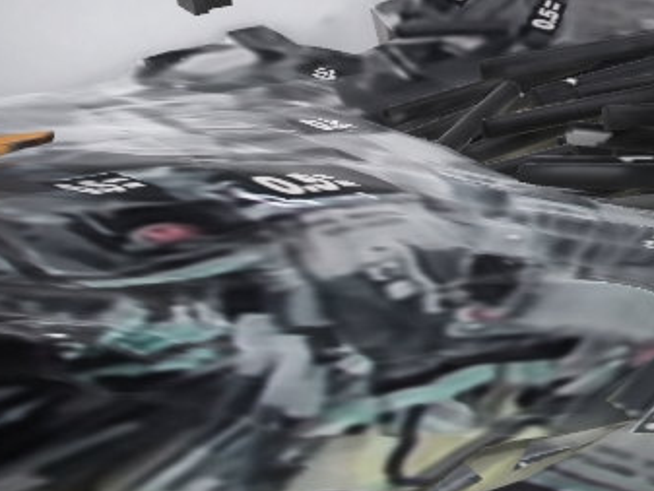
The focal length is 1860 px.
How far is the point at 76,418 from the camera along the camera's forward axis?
1.973ft

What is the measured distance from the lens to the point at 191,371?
629 mm

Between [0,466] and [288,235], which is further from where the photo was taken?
[288,235]

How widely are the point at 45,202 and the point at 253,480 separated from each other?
0.195 metres

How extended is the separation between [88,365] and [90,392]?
0.57 inches

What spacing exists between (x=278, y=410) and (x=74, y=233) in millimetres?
138

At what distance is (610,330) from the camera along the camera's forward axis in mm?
657

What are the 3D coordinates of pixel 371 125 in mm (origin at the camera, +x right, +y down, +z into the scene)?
(21, -58, 898)

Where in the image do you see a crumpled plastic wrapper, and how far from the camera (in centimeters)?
(412, 28), 104.2 centimeters

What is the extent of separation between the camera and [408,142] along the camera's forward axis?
34.27 inches

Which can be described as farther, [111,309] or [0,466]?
[111,309]

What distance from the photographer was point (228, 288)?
2.267ft

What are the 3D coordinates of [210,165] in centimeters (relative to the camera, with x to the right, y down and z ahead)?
(-4.8, -3.3, 77.1)

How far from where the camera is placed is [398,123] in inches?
37.75

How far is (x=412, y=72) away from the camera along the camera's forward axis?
101.5 cm

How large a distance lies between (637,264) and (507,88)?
269 millimetres

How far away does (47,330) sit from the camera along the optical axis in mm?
637

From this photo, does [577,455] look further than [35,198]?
No
